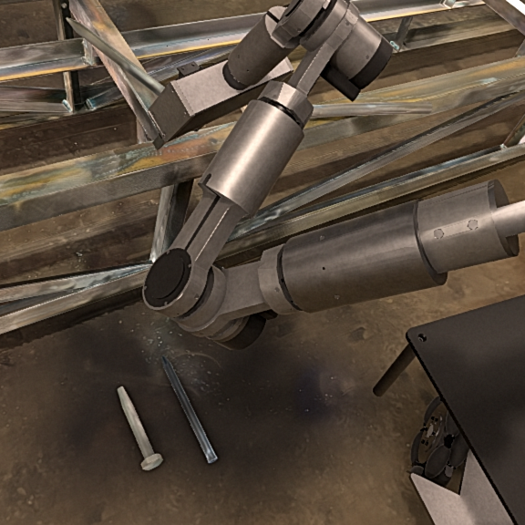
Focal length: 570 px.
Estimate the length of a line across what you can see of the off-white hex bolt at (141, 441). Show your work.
Actual size: about 14.0 cm
Endpoints: (119, 397), (154, 467)
Size in pixels = sqrt((154 - 119)^2 + (467 - 397)^2) = 78 px
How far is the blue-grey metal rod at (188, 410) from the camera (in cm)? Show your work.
Actual size: about 21.6 cm
Endpoints: (163, 355), (213, 461)
Size in pixels = sqrt((213 - 163)^2 + (461 - 355)^2) = 117 px
Depth = focal length * actual size / size in pixels = 570 * 21.6 / 117 = 105.2 cm
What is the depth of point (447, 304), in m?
1.259
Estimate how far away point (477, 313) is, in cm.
83.4
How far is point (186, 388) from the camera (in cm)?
104.1
